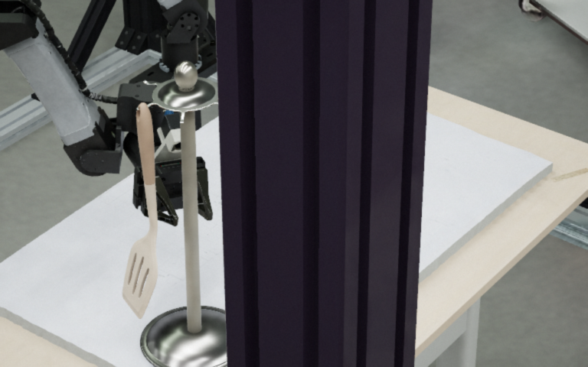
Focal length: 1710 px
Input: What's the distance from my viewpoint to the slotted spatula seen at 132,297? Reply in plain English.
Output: The depth of the slotted spatula seen at 132,297 is 2.25 metres.
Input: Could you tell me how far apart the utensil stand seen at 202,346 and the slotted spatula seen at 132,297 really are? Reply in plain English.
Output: The Euclidean distance from the utensil stand seen at 202,346 to the slotted spatula seen at 132,297 measures 0.13 metres.
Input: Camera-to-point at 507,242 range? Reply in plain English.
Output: In this image, the depth of the point at 507,242 is roughly 2.56 metres.
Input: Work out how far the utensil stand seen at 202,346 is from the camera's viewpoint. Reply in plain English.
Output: The utensil stand seen at 202,346 appears at a camera distance of 2.30 metres.
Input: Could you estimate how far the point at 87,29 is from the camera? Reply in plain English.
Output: The camera is separated from the point at 87,29 by 4.09 metres.
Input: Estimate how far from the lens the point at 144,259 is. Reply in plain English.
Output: From the look of it, the point at 144,259 is 2.22 metres from the camera.
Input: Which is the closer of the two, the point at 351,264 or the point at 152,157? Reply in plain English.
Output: Of the point at 351,264 and the point at 152,157, nearest the camera position is the point at 351,264.
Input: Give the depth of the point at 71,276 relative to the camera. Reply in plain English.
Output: The range from the camera to the point at 71,276 is 2.46 metres.
